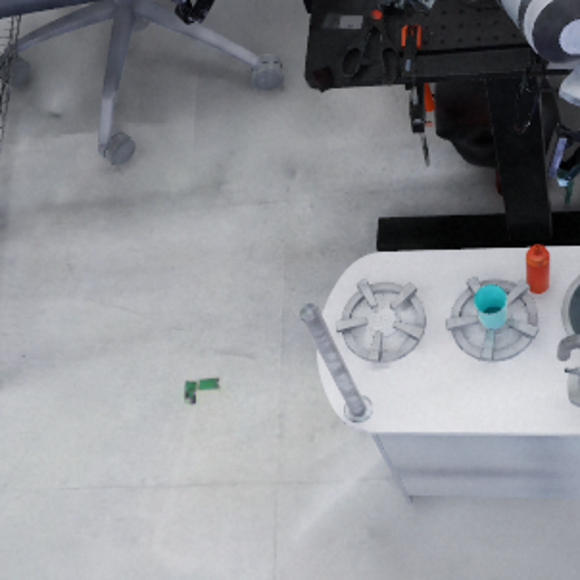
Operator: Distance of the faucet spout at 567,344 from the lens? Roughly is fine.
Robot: 1.7 m.
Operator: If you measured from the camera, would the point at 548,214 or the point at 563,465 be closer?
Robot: the point at 563,465
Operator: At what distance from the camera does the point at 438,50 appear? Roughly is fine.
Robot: 1.8 m.
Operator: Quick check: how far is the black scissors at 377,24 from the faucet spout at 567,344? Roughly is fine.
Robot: About 0.5 m.
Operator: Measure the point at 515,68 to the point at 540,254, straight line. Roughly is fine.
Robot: roughly 0.3 m
